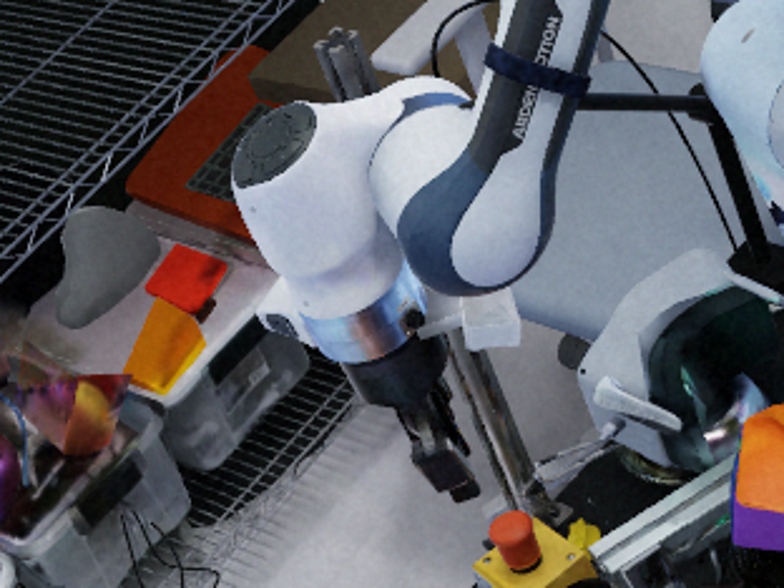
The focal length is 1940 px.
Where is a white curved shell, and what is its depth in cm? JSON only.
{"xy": [694, 302], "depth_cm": 169.7}
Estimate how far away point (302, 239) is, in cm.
129.8
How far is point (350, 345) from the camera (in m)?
1.37
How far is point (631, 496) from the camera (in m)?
1.72
